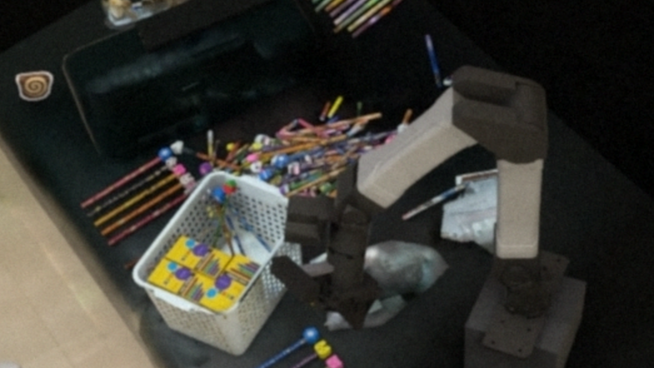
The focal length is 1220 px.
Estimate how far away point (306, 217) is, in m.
1.692
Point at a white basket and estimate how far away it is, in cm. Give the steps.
Position in the image: (234, 326)
Edge pixels: (175, 330), (274, 186)
Span in pixels = √((274 − 175)² + (330 − 186)²) = 175 px
True span ≈ 29.5 cm
Distance from the camera = focal length × true span ÷ span in pixels = 1220 × 29.5 ÷ 175 = 205.7 cm
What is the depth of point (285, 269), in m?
1.718
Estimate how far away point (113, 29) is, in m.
2.534
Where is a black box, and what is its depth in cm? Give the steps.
Position in the image: (189, 93)
Edge pixels: (80, 112), (307, 18)
Span in pixels = √((307 − 80)² + (112 − 18)²) = 246 px
True span ≈ 45.4 cm
Distance from the camera = focal length × true span ÷ span in pixels = 1220 × 45.4 ÷ 246 = 225.2 cm
